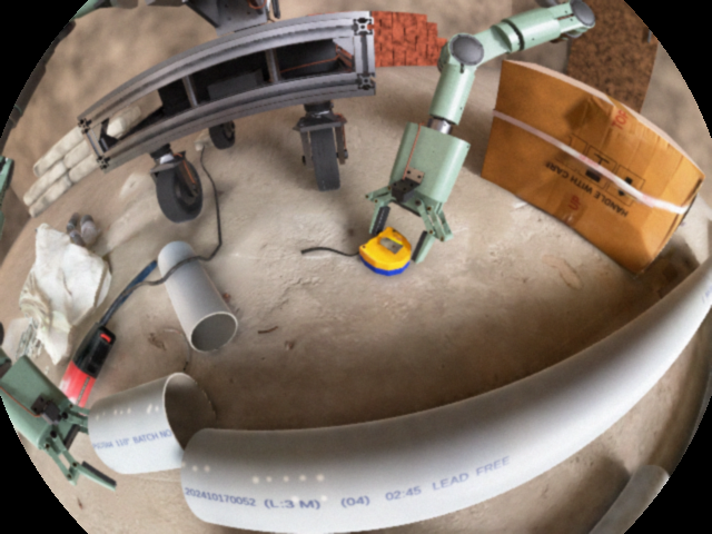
The camera sees the angle grinder at [90, 365] at a depth of 273 millimeters.
The distance from the camera to the brown cardboard box at [634, 196] is 275 millimeters.
Of point [322, 180] and point [446, 306], the lower depth value goes to point [446, 306].
The segment joining the beige sack at [62, 294] and point [585, 374] has a length of 879 millimeters.
From the lens, the beige sack at [62, 294] is about 298 millimeters away.
In the depth comparison of point [398, 444] and point [468, 73], the closer one is point [398, 444].
